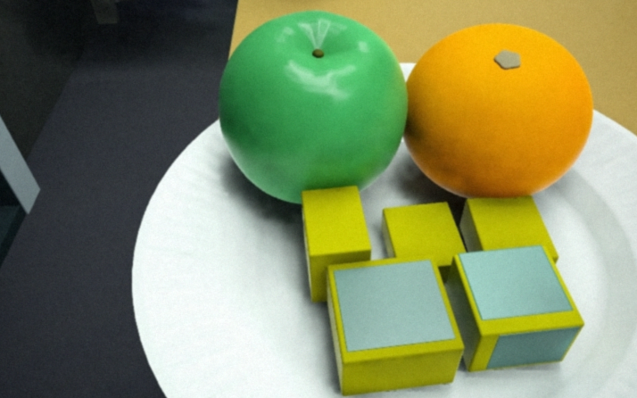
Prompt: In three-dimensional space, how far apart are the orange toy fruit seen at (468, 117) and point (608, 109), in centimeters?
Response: 13.2 cm

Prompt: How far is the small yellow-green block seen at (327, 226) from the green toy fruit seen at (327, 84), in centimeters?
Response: 5.0 cm

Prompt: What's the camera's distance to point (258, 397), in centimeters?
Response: 17.6 cm

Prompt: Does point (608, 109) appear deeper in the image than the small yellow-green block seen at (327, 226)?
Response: yes

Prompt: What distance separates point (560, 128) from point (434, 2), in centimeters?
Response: 20.5 cm

